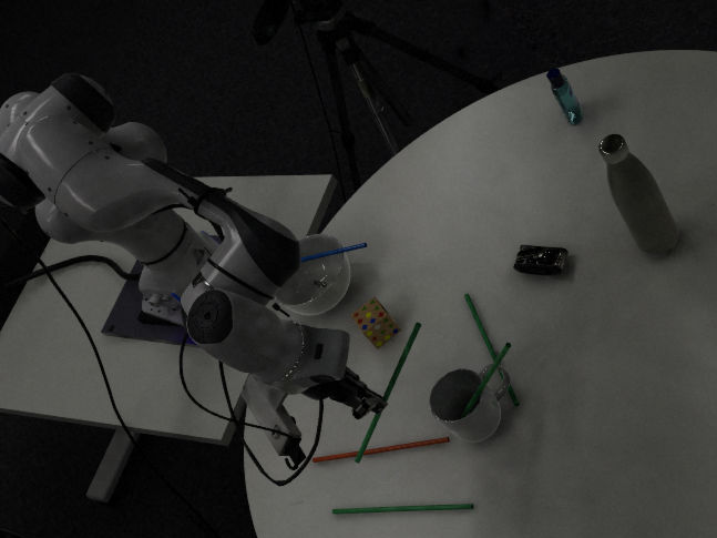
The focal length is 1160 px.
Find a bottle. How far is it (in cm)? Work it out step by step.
Position in the image: (652, 224)
Opposite edges: (621, 215), (662, 194)
Size in the image = sqrt((662 - 621)^2 + (215 - 194)^2) = 46 px
True size ≈ 6.9 cm
Depth = focal length * true size / size in the image = 1160 * 6.9 / 46 = 174.0 cm
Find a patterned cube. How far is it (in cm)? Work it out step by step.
Position in the image: (383, 323)
Opposite edges: (362, 306), (388, 339)
Size in the image = sqrt((388 - 362)^2 + (339 - 306)^2) = 42 px
True size ≈ 7.3 cm
Depth = focal length * true size / size in the image = 1160 * 7.3 / 42 = 201.6 cm
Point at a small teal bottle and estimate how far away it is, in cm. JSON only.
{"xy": [570, 102], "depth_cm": 203.9}
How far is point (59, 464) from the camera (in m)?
3.31
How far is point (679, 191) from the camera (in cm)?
189.7
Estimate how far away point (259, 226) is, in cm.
149.2
